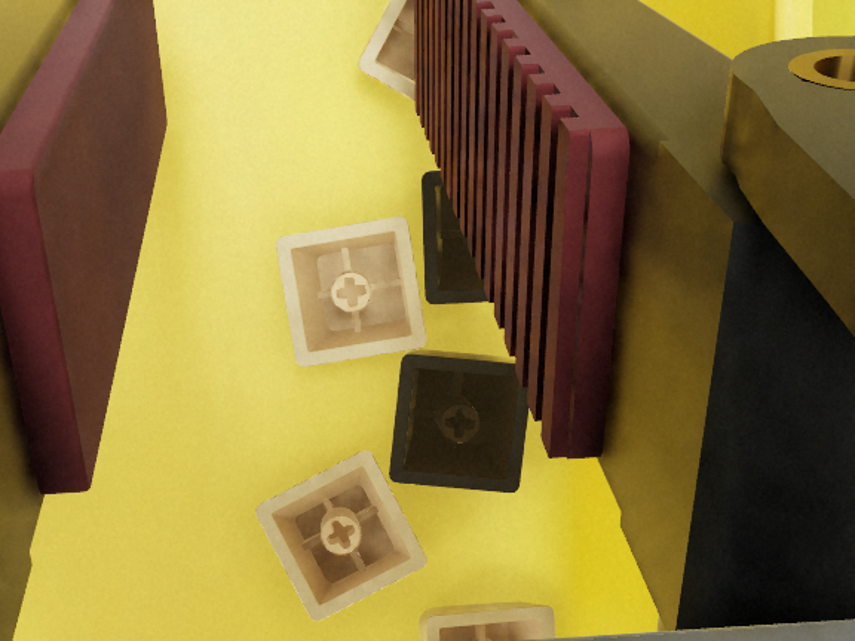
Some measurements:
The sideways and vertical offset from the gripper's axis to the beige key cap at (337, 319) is 8 millimetres right and 45 millimetres down.
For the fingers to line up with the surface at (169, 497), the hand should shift 17 millimetres left.
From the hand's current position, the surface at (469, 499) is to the right.
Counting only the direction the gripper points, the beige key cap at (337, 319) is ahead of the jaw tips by 16 millimetres.
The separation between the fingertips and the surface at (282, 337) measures 52 millimetres.
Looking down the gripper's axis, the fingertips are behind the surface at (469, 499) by 7 millimetres.
